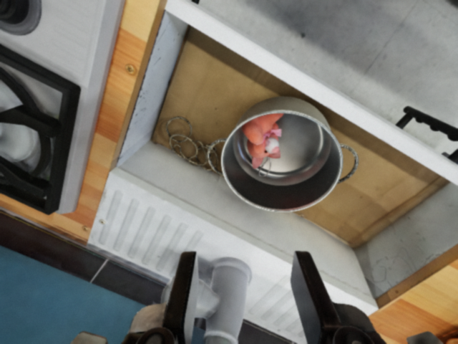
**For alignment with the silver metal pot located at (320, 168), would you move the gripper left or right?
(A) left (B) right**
B

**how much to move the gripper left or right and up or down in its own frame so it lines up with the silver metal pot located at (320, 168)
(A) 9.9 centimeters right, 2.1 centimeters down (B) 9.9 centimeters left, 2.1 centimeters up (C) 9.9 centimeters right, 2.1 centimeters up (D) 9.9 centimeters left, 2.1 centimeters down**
A

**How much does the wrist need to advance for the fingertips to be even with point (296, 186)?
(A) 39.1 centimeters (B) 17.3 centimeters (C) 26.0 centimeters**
B

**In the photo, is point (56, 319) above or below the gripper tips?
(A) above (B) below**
B

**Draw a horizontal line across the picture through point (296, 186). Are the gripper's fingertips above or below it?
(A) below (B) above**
A

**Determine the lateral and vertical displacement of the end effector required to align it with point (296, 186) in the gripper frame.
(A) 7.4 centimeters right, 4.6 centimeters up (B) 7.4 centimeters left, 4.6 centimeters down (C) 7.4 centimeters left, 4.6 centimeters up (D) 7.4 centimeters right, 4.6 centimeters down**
D

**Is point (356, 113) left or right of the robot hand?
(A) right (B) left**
A

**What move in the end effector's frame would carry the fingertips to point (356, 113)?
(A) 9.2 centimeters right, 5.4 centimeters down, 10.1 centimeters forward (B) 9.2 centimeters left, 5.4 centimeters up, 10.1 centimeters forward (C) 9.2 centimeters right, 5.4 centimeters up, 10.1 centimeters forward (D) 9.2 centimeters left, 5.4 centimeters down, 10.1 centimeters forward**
C

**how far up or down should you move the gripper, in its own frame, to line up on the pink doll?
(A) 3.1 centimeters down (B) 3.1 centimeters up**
B

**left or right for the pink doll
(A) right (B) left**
A

